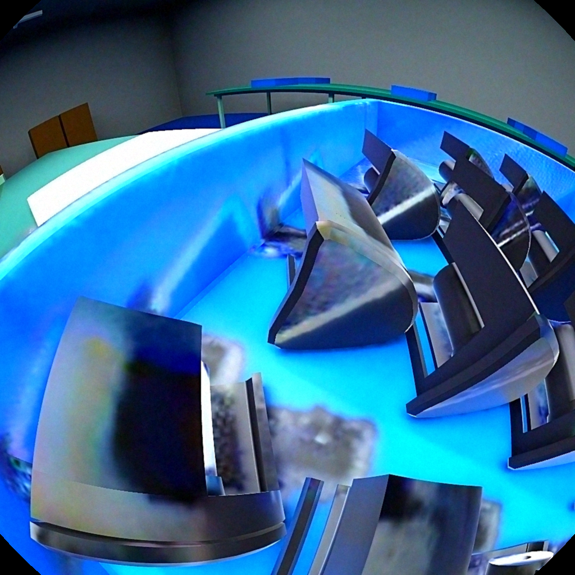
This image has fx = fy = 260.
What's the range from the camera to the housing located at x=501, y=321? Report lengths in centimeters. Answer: 5.2
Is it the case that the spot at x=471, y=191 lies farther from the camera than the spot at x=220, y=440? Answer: yes
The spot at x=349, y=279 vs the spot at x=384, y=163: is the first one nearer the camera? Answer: yes
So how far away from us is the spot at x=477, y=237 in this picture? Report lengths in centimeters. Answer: 6.5
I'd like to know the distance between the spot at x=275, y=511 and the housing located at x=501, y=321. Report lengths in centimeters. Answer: 7.5
